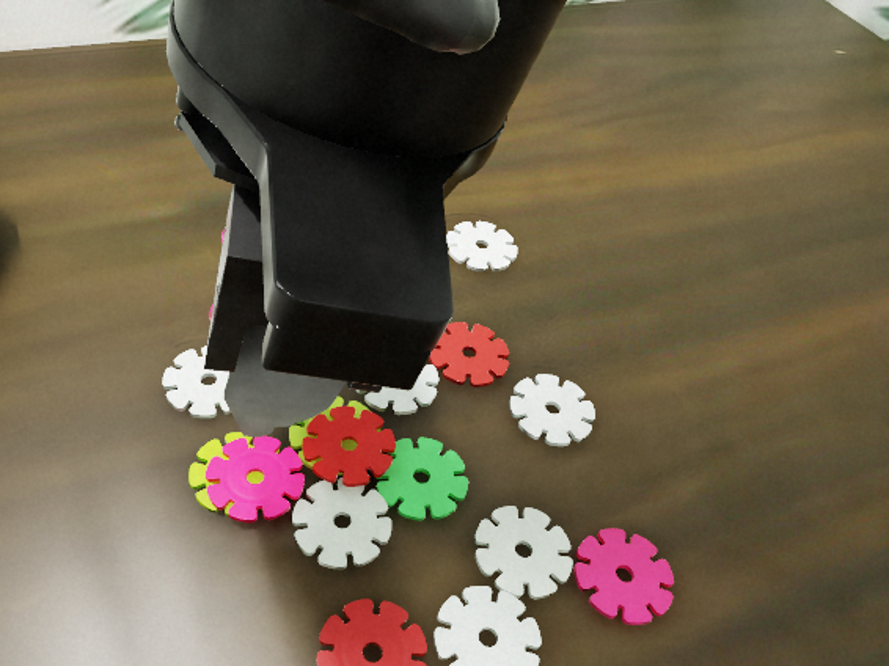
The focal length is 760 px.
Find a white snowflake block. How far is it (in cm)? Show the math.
Location: (327, 541)
Endpoints: (294, 508), (387, 541)
Size in the image = sqrt((387 - 294)^2 + (541 - 508)^2) = 99 px
Actual size ≈ 3.2 cm
Depth = focal length * actual size / size in the image = 760 * 3.2 / 99 = 24.6 cm
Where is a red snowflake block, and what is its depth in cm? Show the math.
Location: (368, 453)
Endpoints: (306, 436), (391, 456)
Size in the image = sqrt((391 - 306)^2 + (456 - 436)^2) = 87 px
Actual size ≈ 3.0 cm
Depth = focal length * actual size / size in the image = 760 * 3.0 / 87 = 26.2 cm
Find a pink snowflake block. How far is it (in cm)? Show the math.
Location: (277, 476)
Endpoints: (220, 482), (303, 475)
Size in the image = sqrt((303 - 220)^2 + (482 - 475)^2) = 83 px
Actual size ≈ 2.7 cm
Depth = focal length * actual size / size in the image = 760 * 2.7 / 83 = 24.7 cm
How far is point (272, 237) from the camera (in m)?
0.107
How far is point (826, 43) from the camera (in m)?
0.514
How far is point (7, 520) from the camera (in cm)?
23.4
